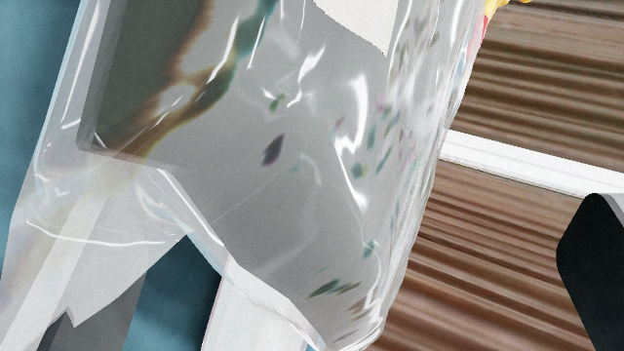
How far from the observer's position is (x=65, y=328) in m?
0.064

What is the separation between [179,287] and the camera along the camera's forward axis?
12.8 cm

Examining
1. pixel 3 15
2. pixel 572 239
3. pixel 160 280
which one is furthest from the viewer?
pixel 160 280

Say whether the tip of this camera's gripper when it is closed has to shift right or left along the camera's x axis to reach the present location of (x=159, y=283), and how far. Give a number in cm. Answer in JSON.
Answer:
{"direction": "left", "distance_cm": 4.8}

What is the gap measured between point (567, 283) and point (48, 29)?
0.105 meters

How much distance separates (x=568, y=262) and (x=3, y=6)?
4.22 inches

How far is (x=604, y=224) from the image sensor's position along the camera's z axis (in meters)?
0.080

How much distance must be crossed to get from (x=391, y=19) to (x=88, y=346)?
0.238 ft

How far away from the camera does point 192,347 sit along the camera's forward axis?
0.472 feet

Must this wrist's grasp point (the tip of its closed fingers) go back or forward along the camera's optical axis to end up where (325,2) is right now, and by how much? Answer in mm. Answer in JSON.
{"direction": "back", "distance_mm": 28}

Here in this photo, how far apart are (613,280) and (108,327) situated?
8.6cm

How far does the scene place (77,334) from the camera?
67mm

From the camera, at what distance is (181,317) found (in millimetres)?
133

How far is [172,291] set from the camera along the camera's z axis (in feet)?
0.409

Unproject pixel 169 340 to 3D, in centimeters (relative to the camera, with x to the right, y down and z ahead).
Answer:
(-4.1, 4.7, 13.0)

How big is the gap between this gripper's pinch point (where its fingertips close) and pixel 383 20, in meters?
0.036

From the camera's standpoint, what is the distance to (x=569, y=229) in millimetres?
91

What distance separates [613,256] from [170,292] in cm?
10.3

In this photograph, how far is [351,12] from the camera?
7.1 cm

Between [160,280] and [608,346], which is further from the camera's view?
[160,280]

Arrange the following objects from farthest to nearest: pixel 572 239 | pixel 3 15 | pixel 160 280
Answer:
pixel 160 280 → pixel 572 239 → pixel 3 15

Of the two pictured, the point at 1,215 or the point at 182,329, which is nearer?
the point at 1,215

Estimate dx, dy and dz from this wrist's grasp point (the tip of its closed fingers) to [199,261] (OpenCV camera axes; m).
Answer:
(-0.041, 0.020, 0.039)

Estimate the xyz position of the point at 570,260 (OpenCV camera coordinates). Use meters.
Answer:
(0.051, 0.017, 0.090)

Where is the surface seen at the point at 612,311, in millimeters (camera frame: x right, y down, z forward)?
(51, 23, 78)

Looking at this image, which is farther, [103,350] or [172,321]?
[172,321]

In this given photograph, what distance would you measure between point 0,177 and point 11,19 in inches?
0.96
